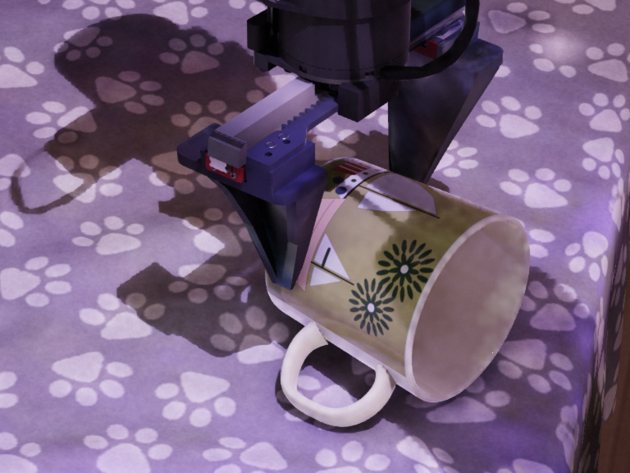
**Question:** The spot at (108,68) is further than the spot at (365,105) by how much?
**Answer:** Approximately 24 centimeters.

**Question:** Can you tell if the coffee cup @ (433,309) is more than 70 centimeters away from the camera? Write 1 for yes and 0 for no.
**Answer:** 1

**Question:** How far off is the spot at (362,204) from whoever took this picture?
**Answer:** Approximately 115 centimeters.

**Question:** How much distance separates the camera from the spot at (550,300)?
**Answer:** Approximately 124 centimeters.

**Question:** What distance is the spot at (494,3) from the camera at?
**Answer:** Approximately 143 centimeters.

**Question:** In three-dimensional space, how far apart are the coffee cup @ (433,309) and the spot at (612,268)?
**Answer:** Approximately 13 centimeters.

